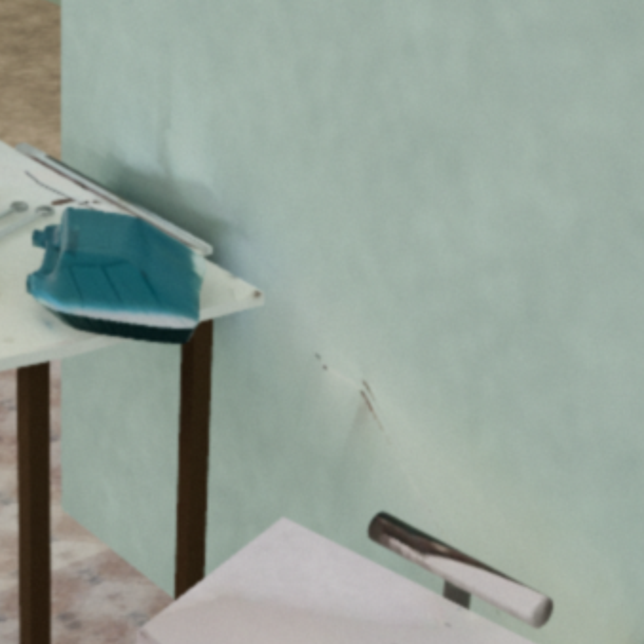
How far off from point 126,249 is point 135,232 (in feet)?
0.24

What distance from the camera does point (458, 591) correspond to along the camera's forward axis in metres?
2.51

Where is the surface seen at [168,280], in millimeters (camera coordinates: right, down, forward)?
(-224, -61, 2614)

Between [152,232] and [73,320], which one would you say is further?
[152,232]

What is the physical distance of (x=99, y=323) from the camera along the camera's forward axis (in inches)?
100.15

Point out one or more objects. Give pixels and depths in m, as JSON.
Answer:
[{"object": "teal plastic tool case", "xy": [147, 284], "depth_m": 2.571}]

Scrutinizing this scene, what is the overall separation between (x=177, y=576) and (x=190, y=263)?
58.6 centimetres

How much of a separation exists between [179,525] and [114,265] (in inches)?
21.60

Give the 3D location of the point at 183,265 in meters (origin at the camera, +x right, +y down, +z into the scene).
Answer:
(-0.207, -0.085, 2.686)

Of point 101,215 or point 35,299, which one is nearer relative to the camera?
point 35,299

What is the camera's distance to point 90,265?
2.60m

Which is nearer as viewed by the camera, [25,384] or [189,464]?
[25,384]

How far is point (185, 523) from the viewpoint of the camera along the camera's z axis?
9.624 ft

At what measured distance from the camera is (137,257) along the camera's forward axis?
103.58 inches

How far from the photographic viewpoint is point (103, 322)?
2.54 meters

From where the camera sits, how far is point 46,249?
2.72m

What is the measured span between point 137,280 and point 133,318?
0.235 feet

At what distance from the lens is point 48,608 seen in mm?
2800
